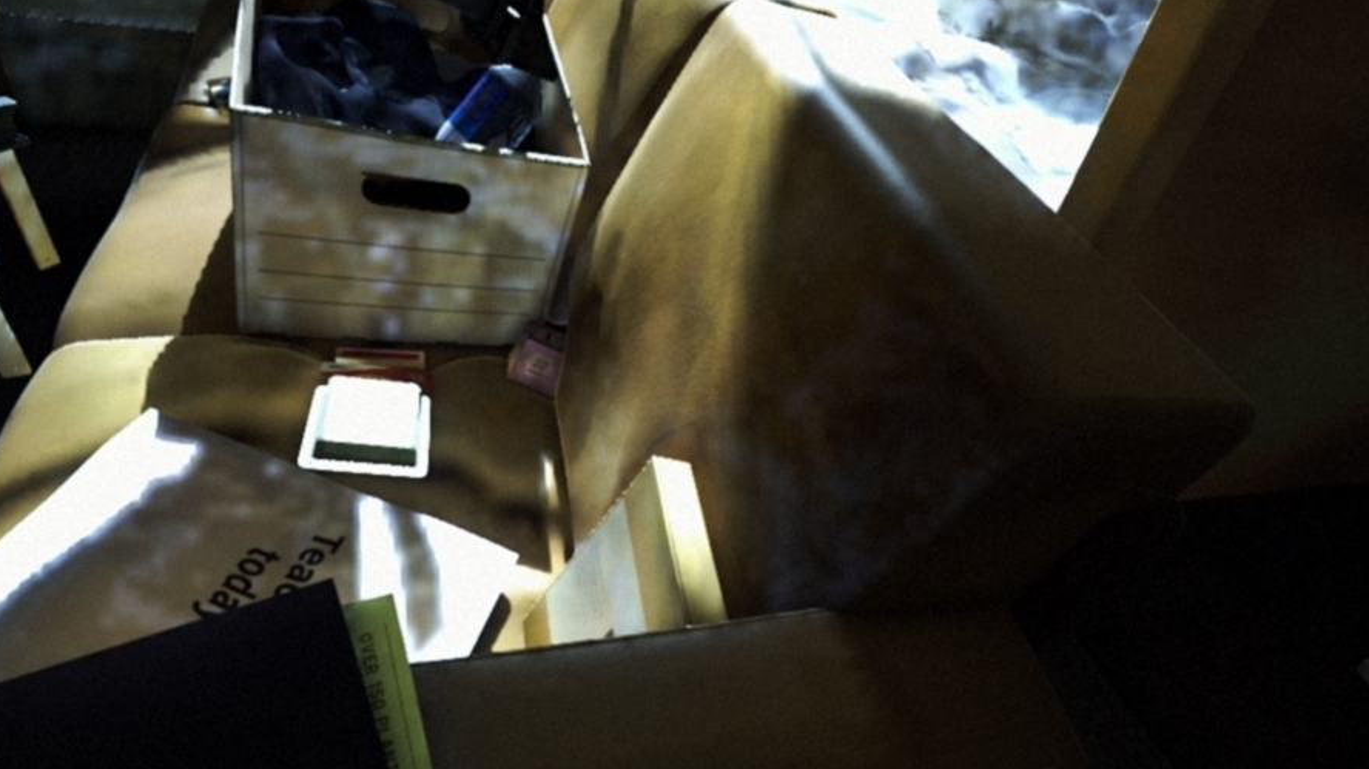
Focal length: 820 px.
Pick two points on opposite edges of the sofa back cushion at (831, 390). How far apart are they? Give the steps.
Actual size ≈ 31.8 cm
Opposite edges: (705, 528), (1023, 182)
Apparent size = √((1023 − 705)² + (528 − 182)²) = 470 px
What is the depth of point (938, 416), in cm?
43.3
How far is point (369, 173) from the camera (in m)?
0.768
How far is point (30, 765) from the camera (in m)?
0.280
